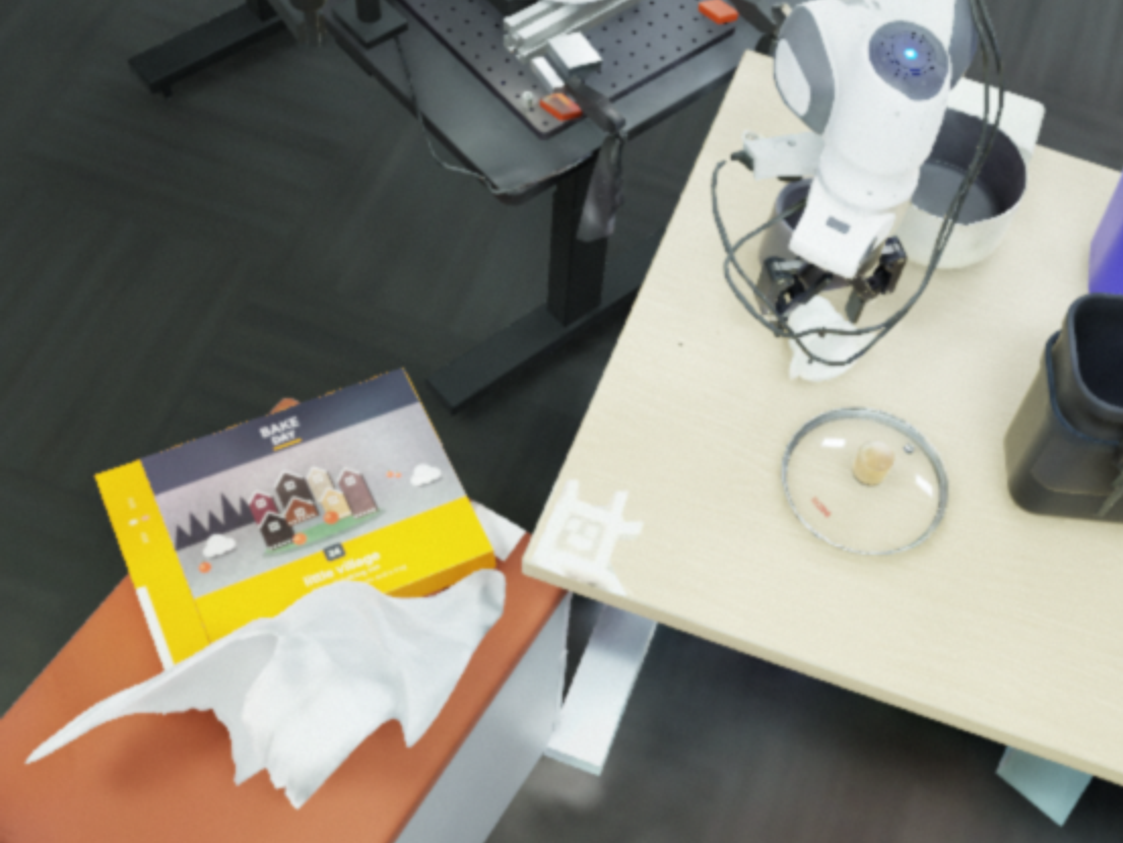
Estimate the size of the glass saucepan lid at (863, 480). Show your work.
Real size ≈ 16.8 cm
Edges: (805, 422), (923, 541)
Apparent size = √((923 - 805)² + (541 - 422)²) = 168 px
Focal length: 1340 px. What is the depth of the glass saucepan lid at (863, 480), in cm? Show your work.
Depth = focal length · real size / apparent size = 1340 · 16.8 / 168 = 134.0 cm
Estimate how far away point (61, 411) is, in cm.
212.2
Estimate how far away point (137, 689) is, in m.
1.192
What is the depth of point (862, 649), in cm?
125.3
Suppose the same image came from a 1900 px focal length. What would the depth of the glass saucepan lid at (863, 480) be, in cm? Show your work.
Depth = focal length · real size / apparent size = 1900 · 16.8 / 168 = 190.0 cm
